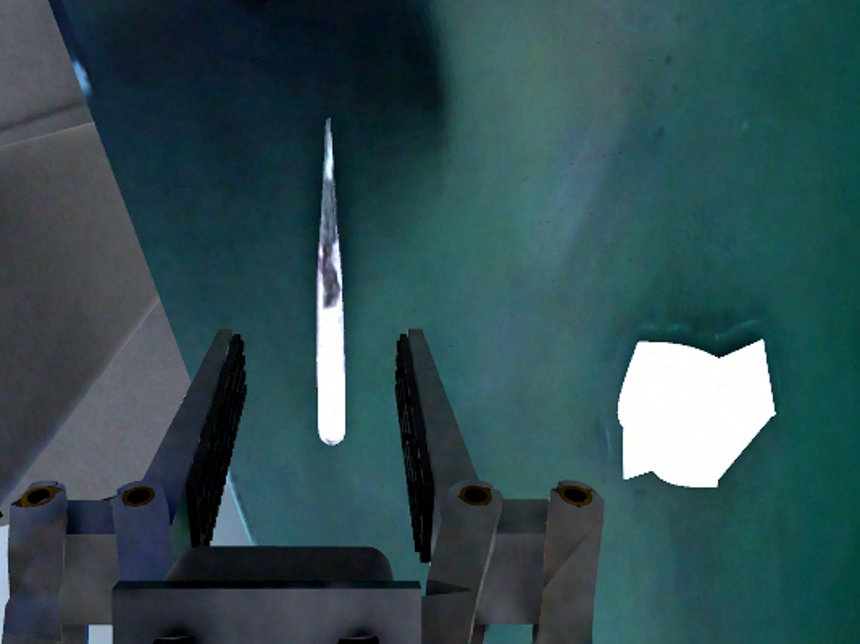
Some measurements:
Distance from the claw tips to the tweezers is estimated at 6.2 cm.
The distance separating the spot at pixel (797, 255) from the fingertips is 19.0 cm.
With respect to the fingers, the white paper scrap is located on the right.
